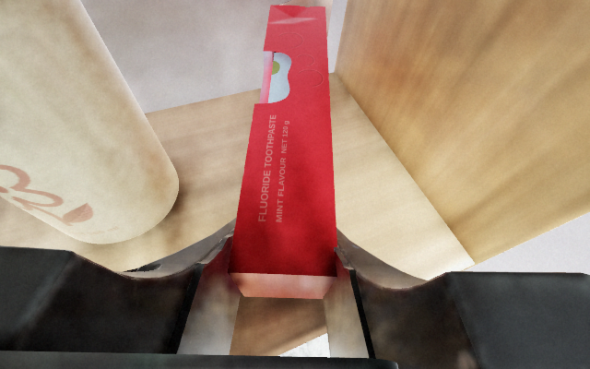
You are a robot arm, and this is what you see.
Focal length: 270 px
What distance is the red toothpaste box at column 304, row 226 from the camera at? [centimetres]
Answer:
The red toothpaste box at column 304, row 226 sits about 10.5 centimetres away.
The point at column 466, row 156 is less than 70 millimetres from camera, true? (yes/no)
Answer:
No
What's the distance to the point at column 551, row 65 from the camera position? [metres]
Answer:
It's 0.104 metres away.
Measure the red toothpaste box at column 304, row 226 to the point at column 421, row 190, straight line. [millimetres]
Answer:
Straight line: 126 millimetres.
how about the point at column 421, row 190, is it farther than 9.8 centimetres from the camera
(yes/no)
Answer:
Yes
